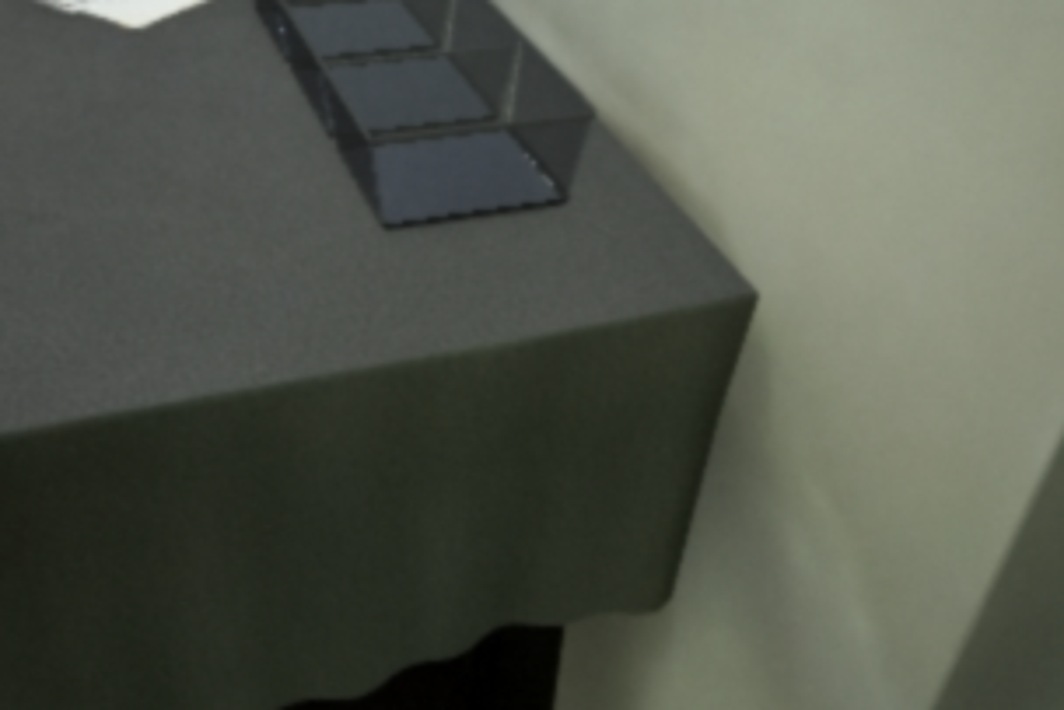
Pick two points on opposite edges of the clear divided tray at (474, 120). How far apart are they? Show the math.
Physical span ≈ 12.9 cm
Edges: (315, 115), (500, 7)
Span in pixels = sqrt((500 - 315)^2 + (115 - 7)^2) = 214 px
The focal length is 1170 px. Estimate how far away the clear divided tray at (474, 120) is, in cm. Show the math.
Distance from the camera = focal length * physical span / span in pixels = 1170 * 12.9 / 214 = 70.5 cm
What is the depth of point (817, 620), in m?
0.589
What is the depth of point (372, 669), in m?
0.669
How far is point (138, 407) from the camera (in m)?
0.491
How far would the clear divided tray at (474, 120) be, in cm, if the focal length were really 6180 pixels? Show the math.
Distance from the camera = focal length * physical span / span in pixels = 6180 * 12.9 / 214 = 372.5 cm
